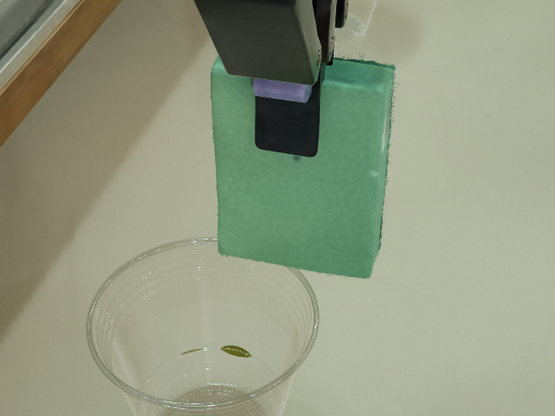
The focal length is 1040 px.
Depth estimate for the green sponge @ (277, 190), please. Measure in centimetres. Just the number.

37.1

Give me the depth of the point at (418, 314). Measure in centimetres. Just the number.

52.9

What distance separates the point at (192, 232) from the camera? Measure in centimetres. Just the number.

57.9

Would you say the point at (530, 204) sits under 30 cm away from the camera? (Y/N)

N

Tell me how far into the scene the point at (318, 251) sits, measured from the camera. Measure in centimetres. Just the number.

38.3

